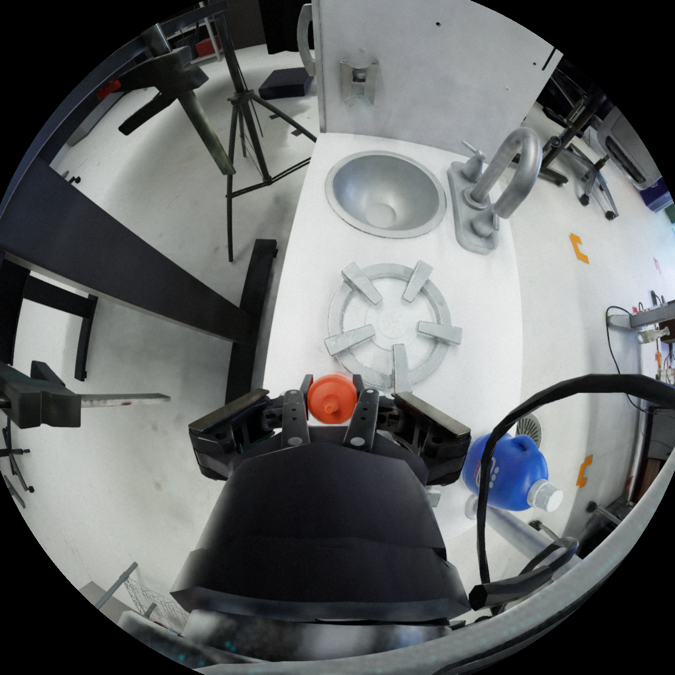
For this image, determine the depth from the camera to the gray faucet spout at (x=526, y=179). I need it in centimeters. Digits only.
13.2
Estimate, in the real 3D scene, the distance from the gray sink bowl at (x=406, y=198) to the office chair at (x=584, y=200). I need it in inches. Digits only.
62.2
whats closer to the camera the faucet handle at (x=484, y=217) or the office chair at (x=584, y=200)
faucet handle
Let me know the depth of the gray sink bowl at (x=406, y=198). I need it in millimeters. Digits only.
335
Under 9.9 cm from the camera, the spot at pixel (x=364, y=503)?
yes
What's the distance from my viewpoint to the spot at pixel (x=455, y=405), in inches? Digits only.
9.6
